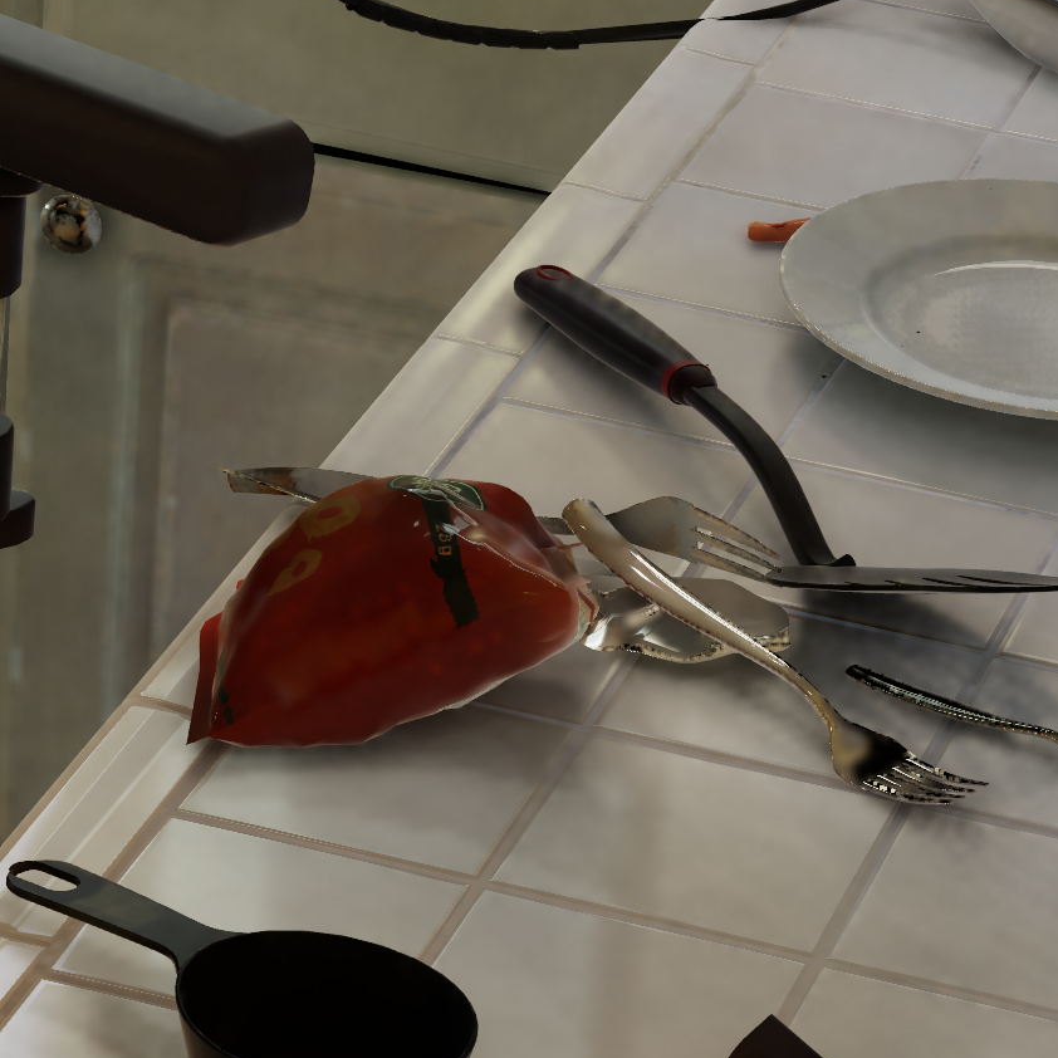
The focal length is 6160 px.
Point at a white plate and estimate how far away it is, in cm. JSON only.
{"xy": [985, 323], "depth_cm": 233.5}
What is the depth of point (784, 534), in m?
2.154
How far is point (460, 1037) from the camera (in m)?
1.800
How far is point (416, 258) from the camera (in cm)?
295.6
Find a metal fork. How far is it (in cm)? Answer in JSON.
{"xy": [877, 752], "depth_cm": 203.4}
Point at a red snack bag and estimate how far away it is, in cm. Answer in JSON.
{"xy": [412, 616], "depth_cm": 198.3}
